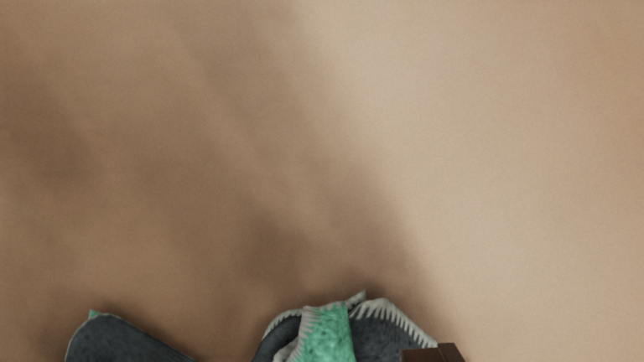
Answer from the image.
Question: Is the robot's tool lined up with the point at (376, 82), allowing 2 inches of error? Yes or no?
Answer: No

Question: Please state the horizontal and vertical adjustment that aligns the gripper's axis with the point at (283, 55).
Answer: 0.2 inches to the left and 3.8 inches up

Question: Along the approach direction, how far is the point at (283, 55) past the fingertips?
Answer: 1.6 inches

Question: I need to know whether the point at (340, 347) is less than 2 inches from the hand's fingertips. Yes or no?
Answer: Yes

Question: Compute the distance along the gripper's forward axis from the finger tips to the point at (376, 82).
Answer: 1.6 inches

